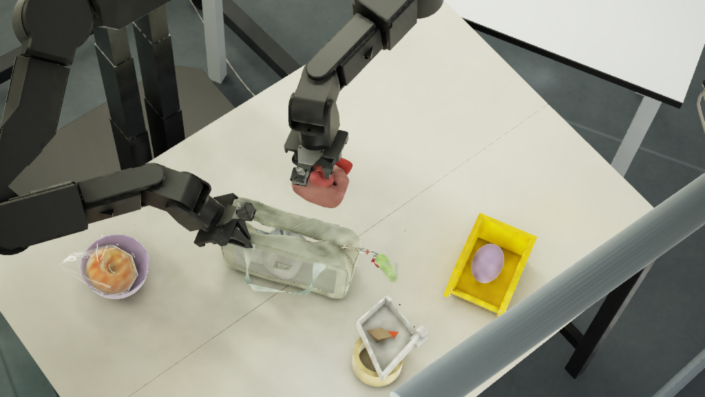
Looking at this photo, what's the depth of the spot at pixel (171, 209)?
2.1 m or so.
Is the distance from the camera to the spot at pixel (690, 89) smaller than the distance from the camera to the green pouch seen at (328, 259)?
No.
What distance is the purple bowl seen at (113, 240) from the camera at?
Looks like 2.3 m.
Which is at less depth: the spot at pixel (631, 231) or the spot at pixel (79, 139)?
The spot at pixel (631, 231).
